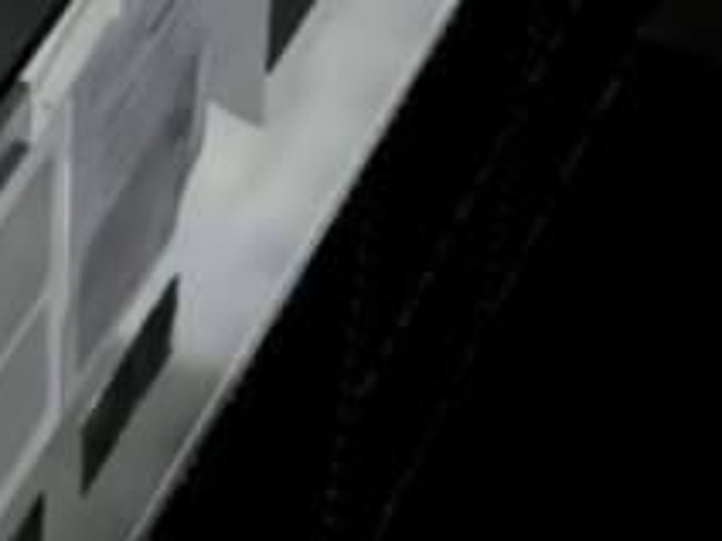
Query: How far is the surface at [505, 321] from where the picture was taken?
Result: Approx. 3.67 m.
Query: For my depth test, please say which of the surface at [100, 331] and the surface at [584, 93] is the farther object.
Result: The surface at [584, 93].
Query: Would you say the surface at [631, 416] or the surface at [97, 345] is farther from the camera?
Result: The surface at [631, 416].
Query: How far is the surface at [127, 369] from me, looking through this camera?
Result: Approx. 2.14 m.
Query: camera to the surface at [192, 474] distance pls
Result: Approx. 2.40 m.
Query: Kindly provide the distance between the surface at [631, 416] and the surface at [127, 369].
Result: Approx. 1.53 m.
